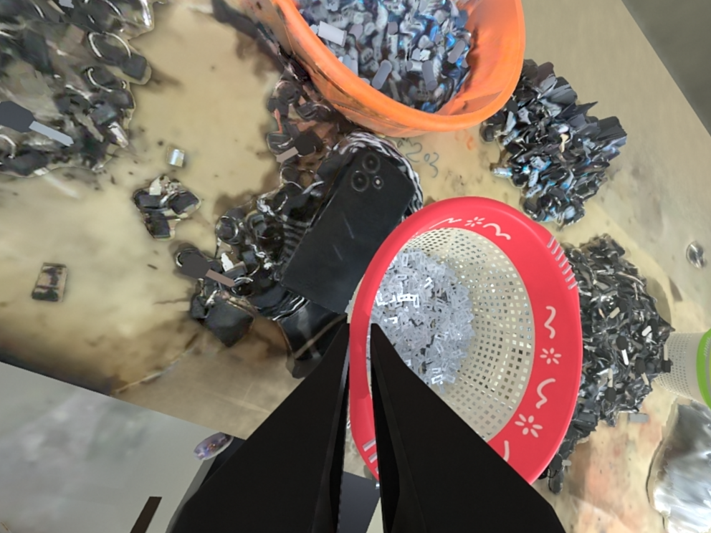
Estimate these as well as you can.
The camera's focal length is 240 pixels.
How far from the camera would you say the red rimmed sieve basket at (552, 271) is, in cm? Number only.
15
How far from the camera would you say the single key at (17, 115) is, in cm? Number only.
19
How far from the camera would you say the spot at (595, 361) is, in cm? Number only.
36
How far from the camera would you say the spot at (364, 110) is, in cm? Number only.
26
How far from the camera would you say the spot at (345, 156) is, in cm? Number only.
25
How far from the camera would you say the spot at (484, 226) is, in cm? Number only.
15
